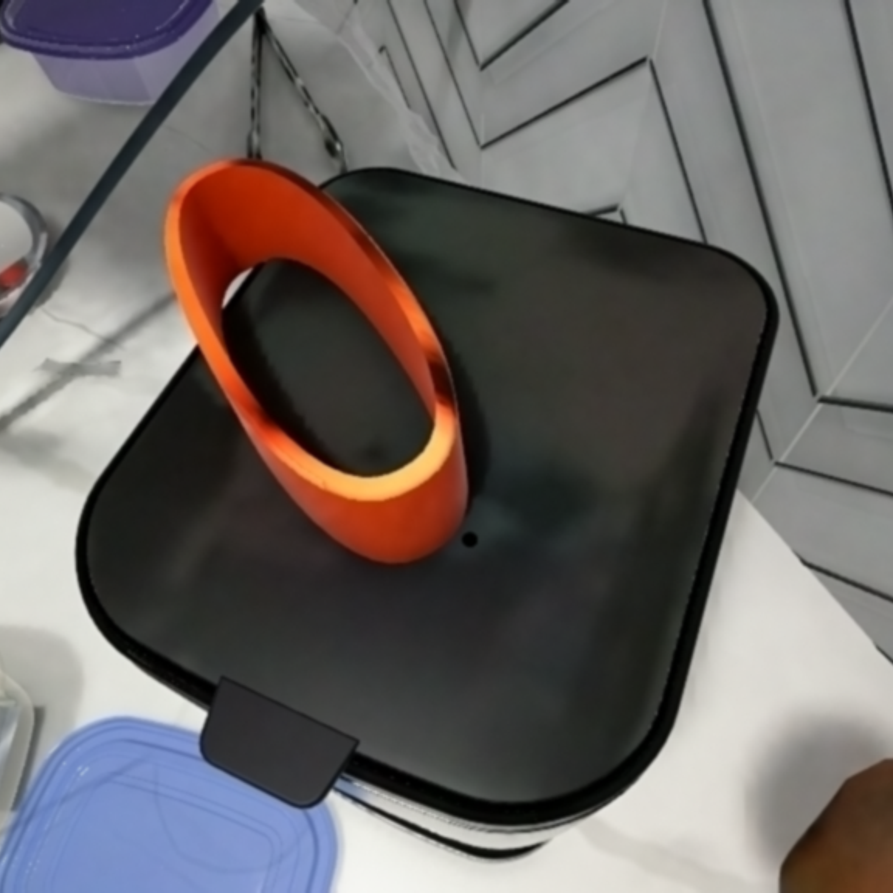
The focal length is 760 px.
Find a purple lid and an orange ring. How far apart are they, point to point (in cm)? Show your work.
Purple lid: pixel (92, 28), depth ≈ 62.5 cm
Orange ring: pixel (417, 515), depth ≈ 14.6 cm
Offset across the image ≈ 44.6 cm
Depth offset = 62.5 − 14.6 = 47.9 cm
Straight-line distance = √(offset across the image² + depth offset²) = √(44.6² + 47.9²) = 65.4 cm
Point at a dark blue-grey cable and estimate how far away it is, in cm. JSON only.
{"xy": [27, 303], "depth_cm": 43.5}
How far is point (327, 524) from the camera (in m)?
0.158
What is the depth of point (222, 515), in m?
0.169
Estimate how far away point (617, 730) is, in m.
0.142
